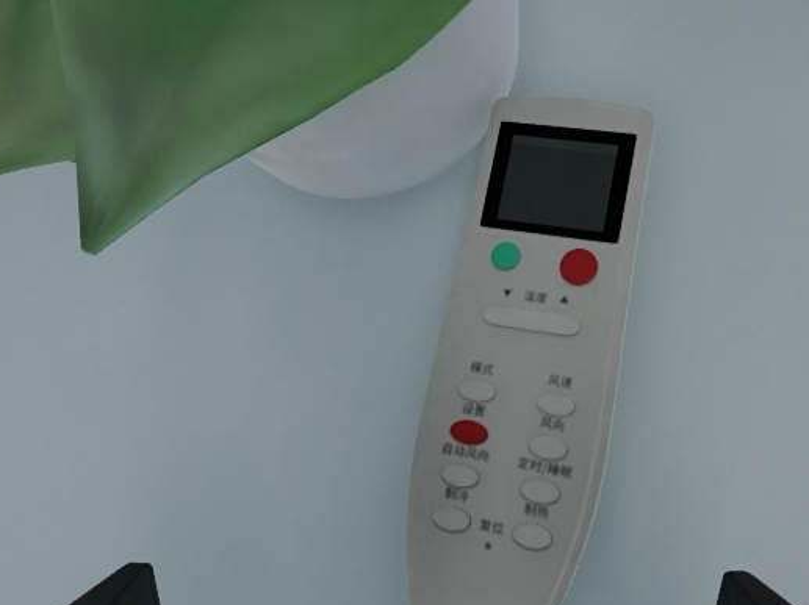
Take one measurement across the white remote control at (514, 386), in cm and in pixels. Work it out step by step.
True size ≈ 4.0 cm
Edges: (430, 372), (614, 403)
Size in pixels = √((614 - 430)² + (403 - 372)²) = 187 px
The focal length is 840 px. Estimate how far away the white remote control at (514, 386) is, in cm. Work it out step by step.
Depth = focal length × true size / size in pixels = 840 × 4.0 / 187 = 18.0 cm
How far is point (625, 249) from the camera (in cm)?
18.2
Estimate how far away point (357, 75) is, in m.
0.098
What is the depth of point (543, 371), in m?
0.180
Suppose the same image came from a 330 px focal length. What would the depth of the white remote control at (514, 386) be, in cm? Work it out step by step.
Depth = focal length × true size / size in pixels = 330 × 4.0 / 187 = 7.1 cm
